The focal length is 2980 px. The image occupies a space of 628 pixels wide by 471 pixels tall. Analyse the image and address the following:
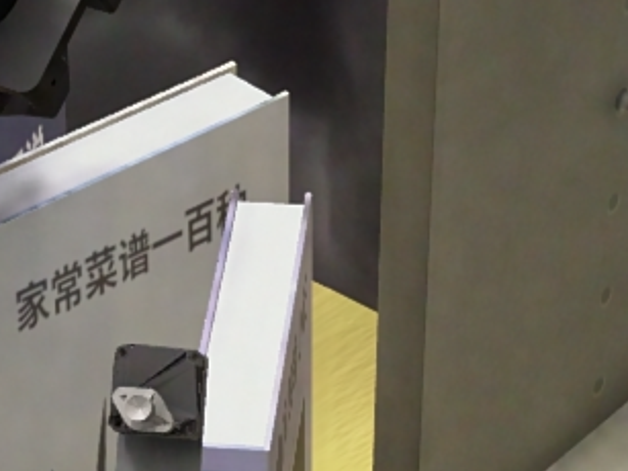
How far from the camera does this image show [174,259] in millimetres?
1205

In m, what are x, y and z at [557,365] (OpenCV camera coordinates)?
(0.069, 0.037, 0.845)

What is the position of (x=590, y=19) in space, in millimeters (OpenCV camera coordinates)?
(73, -57, 788)

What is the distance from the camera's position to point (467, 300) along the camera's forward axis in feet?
2.585

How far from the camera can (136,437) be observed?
87.6 centimetres

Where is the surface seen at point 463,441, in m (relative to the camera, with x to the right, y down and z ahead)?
(0.041, 0.056, 0.815)

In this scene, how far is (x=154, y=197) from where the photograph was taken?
1181 millimetres

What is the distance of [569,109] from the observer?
797 millimetres

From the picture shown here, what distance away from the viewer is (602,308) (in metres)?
0.855

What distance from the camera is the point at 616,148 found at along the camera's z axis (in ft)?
2.712

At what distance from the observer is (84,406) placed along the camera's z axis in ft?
3.946

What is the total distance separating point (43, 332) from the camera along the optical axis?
3.833 feet
